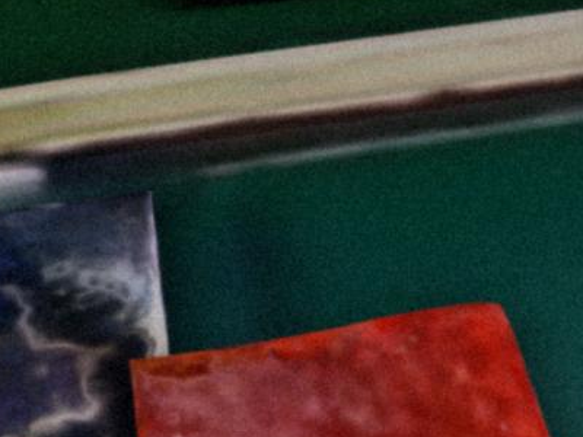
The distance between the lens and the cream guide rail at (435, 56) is 32.7 centimetres.
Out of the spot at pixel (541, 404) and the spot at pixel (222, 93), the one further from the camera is the spot at pixel (222, 93).
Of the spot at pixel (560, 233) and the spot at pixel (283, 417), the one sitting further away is the spot at pixel (560, 233).
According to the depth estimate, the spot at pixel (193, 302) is 28.3 centimetres from the camera.
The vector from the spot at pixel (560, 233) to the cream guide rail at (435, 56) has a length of 6.4 centimetres.
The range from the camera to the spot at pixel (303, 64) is 32.4 centimetres.
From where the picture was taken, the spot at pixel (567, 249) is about 29.6 centimetres away.
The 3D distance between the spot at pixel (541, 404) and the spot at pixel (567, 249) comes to 4.7 centimetres.
